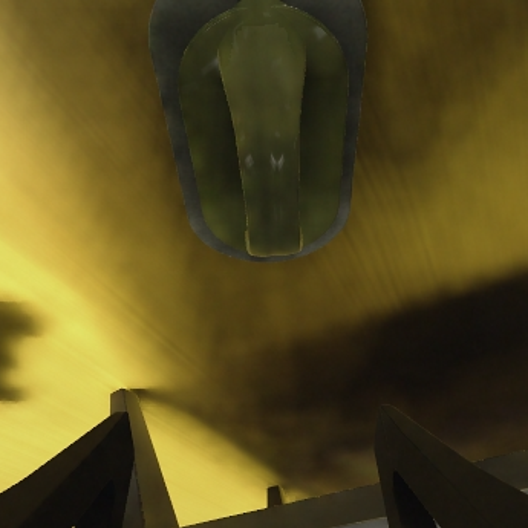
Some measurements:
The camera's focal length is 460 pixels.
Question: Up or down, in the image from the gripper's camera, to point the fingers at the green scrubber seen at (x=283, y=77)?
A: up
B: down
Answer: A

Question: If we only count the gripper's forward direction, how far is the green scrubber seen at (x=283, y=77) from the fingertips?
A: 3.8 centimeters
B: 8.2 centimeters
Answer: B

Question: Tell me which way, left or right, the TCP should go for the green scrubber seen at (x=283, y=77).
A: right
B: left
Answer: A

